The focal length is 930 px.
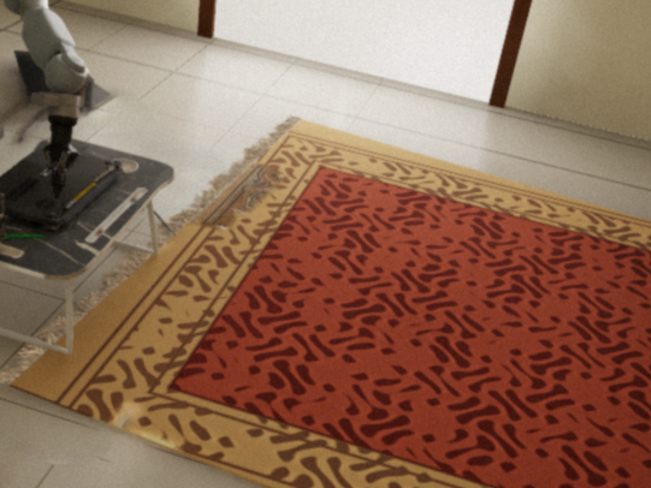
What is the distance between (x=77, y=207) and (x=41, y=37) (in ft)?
1.395

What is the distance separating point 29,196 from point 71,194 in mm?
103

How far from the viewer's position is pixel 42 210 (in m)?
2.288

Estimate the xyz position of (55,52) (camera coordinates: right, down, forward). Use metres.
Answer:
(-0.659, -0.469, 2.273)

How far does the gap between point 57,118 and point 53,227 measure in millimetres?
265

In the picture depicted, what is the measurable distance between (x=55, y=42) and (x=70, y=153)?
0.277 meters

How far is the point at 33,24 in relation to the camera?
91.67 inches

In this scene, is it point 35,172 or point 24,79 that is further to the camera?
point 24,79

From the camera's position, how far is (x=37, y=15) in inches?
91.59

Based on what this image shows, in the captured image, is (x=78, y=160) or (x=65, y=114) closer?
(x=65, y=114)

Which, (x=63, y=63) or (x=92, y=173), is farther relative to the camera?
(x=92, y=173)

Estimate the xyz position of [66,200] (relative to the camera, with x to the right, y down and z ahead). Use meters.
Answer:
(-0.654, -0.111, 2.341)

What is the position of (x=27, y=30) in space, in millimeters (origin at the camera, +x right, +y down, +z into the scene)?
(-751, -537, 2341)

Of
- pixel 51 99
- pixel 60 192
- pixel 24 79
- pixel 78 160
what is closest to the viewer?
pixel 51 99

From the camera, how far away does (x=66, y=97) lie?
2.230m

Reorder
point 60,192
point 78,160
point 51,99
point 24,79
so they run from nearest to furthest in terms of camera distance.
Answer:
point 51,99 → point 60,192 → point 78,160 → point 24,79

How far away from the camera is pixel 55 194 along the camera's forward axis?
227.3 centimetres

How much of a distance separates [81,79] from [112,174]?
336mm

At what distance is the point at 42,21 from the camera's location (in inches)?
90.86

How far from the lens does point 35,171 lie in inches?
96.41

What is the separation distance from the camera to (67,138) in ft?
7.401

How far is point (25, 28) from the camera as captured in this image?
234.7 cm

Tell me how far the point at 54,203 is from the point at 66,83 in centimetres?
30.5
